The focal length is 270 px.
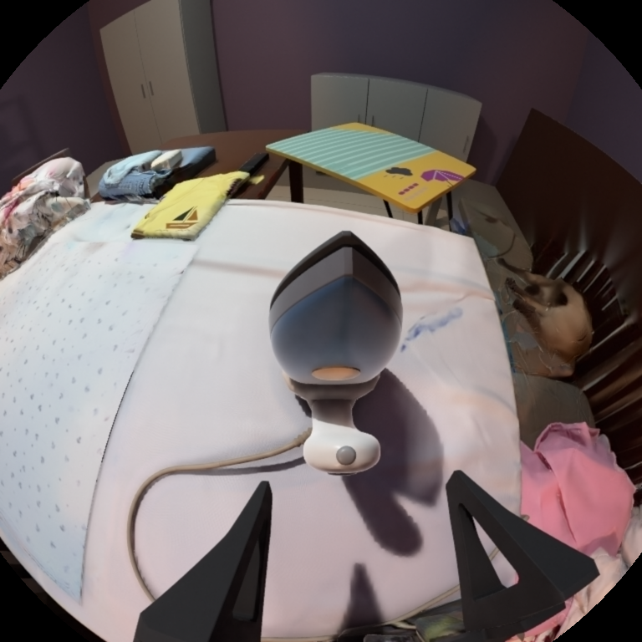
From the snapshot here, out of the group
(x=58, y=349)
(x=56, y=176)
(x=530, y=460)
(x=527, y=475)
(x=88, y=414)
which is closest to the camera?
(x=88, y=414)

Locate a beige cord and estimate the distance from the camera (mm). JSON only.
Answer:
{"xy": [298, 441], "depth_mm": 199}

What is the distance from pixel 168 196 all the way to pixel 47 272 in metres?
0.317

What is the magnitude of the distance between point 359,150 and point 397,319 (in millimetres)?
640

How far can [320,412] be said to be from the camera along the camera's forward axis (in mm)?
203

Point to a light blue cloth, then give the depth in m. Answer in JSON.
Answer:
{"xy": [140, 165], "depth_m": 0.459}

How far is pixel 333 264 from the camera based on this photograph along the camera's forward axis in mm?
98

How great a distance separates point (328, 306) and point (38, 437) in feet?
1.312

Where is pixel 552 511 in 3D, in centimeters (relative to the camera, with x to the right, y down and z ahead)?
(37.1, 30.4, 24.4)

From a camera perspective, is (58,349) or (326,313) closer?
(326,313)

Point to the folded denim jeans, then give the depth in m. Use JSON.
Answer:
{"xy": [136, 185], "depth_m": 0.437}

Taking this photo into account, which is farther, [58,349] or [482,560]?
[58,349]

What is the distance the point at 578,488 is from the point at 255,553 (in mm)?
524

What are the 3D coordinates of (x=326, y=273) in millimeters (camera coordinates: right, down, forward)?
(2, -18, 101)

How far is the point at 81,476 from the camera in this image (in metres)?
0.175

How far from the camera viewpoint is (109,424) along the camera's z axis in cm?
21.3

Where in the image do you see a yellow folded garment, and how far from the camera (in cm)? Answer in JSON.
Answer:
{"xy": [196, 207], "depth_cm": 40.9}

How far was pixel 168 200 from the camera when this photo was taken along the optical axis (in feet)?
1.429

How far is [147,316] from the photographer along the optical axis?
0.959 ft

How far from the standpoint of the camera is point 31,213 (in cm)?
35.6

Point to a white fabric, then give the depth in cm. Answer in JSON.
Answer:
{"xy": [67, 355], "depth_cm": 25.5}

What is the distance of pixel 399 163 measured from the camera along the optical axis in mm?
556
